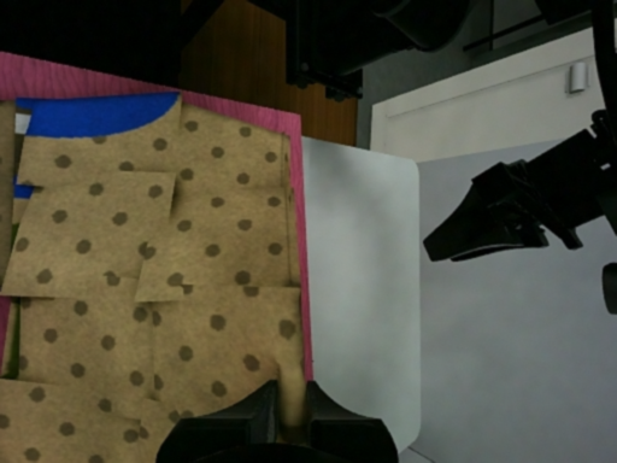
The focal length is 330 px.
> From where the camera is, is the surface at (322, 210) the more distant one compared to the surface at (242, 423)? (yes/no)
yes
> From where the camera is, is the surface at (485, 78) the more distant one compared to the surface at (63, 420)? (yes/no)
yes
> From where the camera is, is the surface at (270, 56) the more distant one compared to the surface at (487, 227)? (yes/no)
yes
